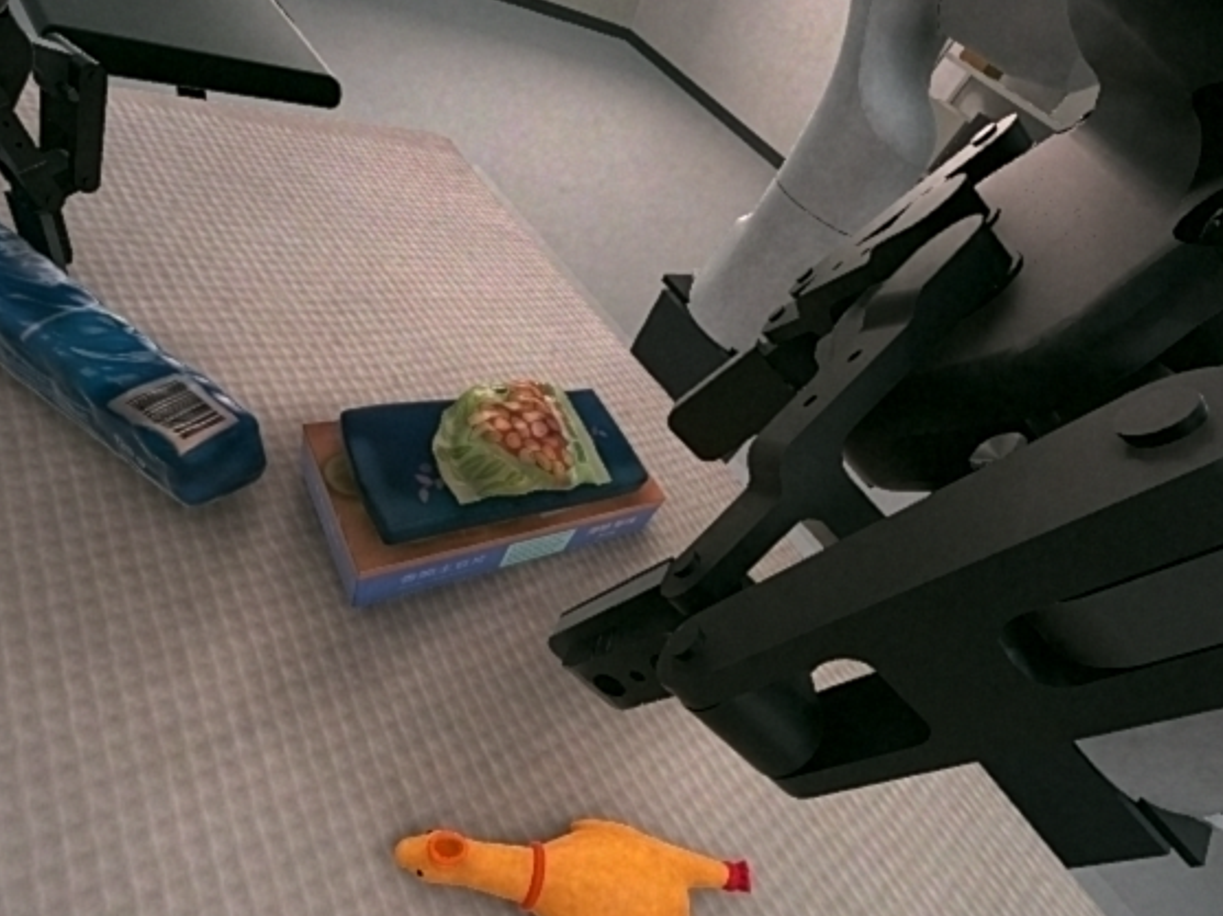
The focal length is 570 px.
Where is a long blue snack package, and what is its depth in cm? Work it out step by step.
Position in the image: (84, 361)
Endpoints: (37, 394), (104, 305)
Span in the image = sqrt((104 - 37)**2 + (394 - 305)**2) = 111 px
Real span ~ 5.4 cm
Depth = focal length * real span / span in the image = 570 * 5.4 / 111 = 27.7 cm
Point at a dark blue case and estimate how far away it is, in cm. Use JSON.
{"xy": [378, 451], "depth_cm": 28.7}
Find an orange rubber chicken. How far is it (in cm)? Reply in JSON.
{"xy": [600, 879], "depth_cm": 22.4}
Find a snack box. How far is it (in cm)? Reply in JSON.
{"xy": [348, 534], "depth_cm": 27.4}
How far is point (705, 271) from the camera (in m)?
0.63
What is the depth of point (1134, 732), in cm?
41.8
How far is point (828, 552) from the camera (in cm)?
6.4
